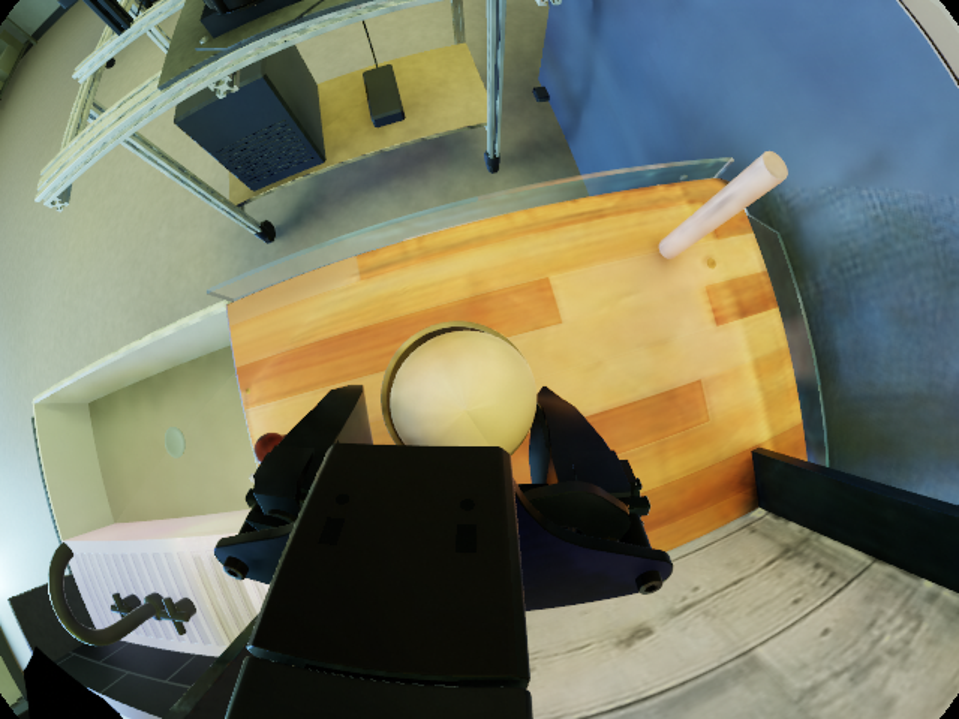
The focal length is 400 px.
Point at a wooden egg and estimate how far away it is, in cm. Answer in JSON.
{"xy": [459, 385], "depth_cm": 9.4}
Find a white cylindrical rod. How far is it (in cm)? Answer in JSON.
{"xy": [752, 180], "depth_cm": 13.8}
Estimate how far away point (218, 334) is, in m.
0.30
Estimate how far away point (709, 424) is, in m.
0.24
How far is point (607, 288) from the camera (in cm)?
24.6
